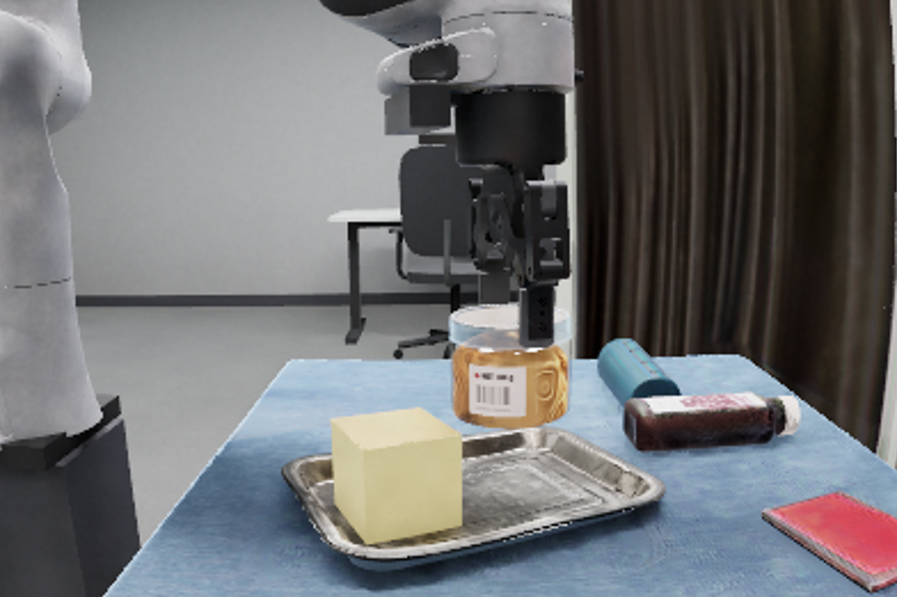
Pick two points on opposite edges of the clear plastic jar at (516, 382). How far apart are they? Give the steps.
Actual size: about 7.9 cm
Edge pixels: (450, 384), (569, 382)
Size in pixels = sqrt((569 - 450)^2 + (384 - 382)^2) = 119 px
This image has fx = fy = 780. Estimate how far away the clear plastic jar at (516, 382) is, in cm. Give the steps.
Distance from the camera = focal length * actual size / size in pixels = 780 * 7.9 / 119 = 51.8 cm
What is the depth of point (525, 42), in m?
0.468
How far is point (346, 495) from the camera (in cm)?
52.4
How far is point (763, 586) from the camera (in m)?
0.408
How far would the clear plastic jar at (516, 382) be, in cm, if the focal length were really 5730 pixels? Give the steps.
Distance from the camera = focal length * actual size / size in pixels = 5730 * 7.9 / 119 = 380.4 cm
